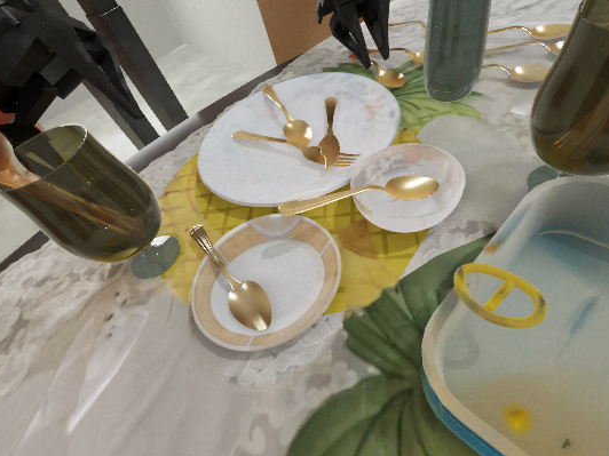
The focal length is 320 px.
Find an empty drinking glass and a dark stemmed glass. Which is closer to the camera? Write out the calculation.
Empty drinking glass: pixel (459, 10), depth ≈ 31.4 cm
Dark stemmed glass: pixel (62, 206), depth ≈ 23.5 cm
Comparison: 23.5 < 31.4
Closer: dark stemmed glass
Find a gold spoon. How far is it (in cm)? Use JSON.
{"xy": [396, 80], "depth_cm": 44.5}
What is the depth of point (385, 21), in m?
0.428
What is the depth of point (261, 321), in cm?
26.7
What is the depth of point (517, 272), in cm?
23.6
